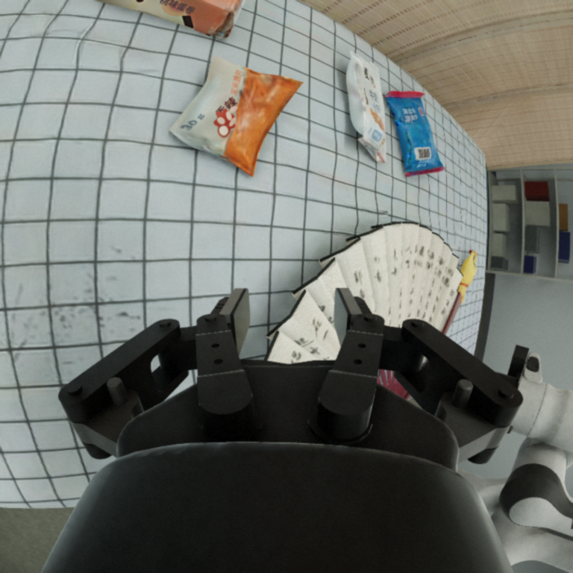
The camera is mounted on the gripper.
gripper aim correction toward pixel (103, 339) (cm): left by 17.5, down by 6.1
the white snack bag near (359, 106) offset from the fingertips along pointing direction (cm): 26.5
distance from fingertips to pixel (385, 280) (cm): 24.2
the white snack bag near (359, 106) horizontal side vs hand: right
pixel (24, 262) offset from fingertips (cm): left by 23.1, up by 2.2, forward by 2.8
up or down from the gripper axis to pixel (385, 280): down
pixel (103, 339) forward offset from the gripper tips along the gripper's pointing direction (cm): 5.5
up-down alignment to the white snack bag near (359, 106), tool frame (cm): up by 18.5
